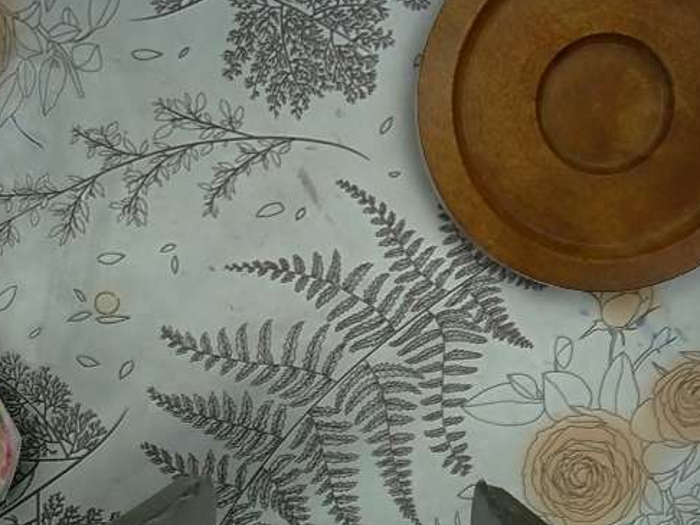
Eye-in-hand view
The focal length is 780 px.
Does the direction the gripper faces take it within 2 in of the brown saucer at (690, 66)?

no

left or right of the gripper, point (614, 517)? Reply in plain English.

The lateral correction needed for point (614, 517) is to the right.

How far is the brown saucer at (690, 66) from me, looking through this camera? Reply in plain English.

Measured from the camera, the brown saucer at (690, 66) is 8.9 in away.

